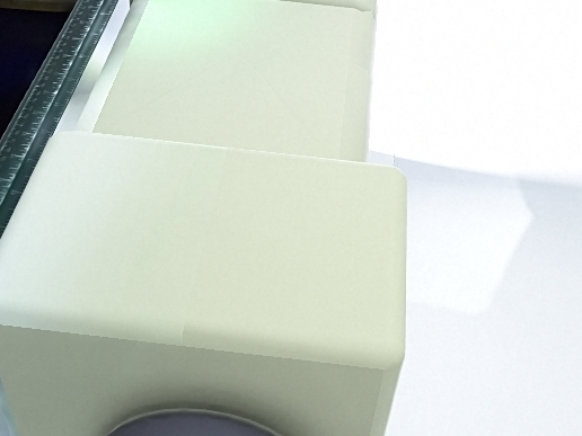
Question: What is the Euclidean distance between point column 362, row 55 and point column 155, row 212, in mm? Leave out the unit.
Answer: 119

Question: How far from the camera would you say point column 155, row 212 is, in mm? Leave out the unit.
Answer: 259

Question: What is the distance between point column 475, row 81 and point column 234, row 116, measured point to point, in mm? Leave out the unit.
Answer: 455

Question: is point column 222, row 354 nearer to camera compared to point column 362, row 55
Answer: yes

